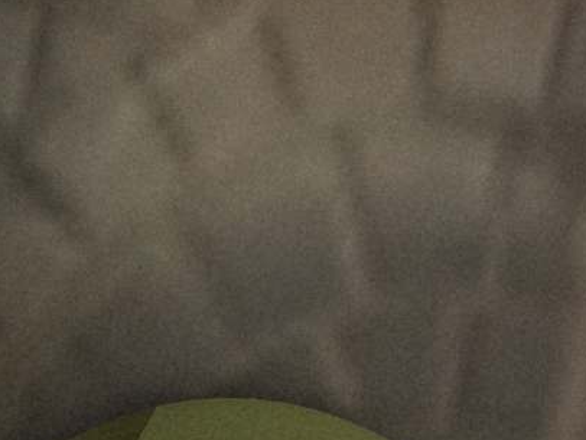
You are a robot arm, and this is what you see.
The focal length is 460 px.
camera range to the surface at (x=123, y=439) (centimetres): 10.5
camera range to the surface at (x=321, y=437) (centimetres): 10.7
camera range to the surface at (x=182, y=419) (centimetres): 11.0
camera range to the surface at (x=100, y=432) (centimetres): 11.4
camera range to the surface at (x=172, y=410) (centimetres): 11.6
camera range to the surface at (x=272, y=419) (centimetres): 11.2
